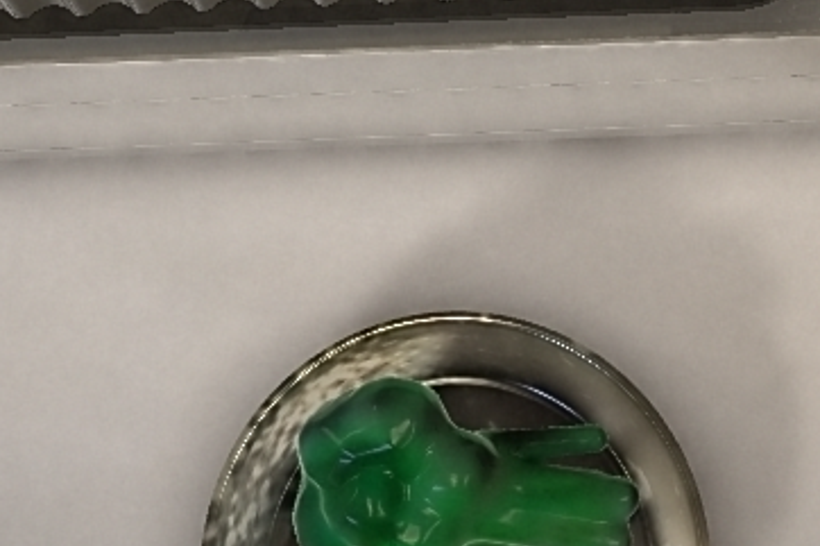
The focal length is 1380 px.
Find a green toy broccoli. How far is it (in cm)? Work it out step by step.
Pixel: (370, 485)
Endpoints: (294, 525), (604, 447)
Size in pixels = √((604 − 294)² + (525 − 447)²) = 320 px
Actual size ≈ 5.7 cm
Distance = focal length × actual size / size in pixels = 1380 × 5.7 / 320 = 24.6 cm
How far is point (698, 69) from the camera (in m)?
0.28
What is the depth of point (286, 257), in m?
0.30
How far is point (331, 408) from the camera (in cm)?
24.1
